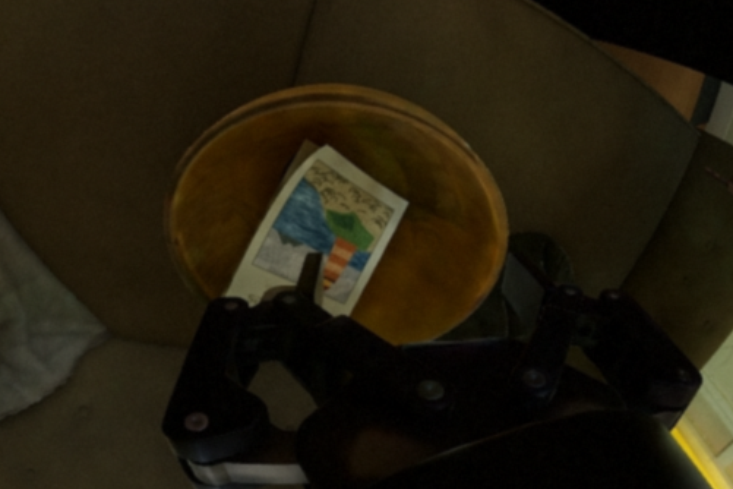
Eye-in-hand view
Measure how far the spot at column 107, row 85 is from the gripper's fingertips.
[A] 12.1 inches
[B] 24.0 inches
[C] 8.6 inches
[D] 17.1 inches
A
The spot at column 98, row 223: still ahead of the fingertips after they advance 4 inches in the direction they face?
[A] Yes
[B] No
A
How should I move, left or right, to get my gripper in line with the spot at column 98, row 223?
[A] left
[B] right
A
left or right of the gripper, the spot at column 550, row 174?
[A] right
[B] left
A
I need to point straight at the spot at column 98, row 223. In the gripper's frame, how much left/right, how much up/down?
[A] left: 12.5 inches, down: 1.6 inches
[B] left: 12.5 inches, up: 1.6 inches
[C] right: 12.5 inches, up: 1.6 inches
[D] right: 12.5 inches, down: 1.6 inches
A
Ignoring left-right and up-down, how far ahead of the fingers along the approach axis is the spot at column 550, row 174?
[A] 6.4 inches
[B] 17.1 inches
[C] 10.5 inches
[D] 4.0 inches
C
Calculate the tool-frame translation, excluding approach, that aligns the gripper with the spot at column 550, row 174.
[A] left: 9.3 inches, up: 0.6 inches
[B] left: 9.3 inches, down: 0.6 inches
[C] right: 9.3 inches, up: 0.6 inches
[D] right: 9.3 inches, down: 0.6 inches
D
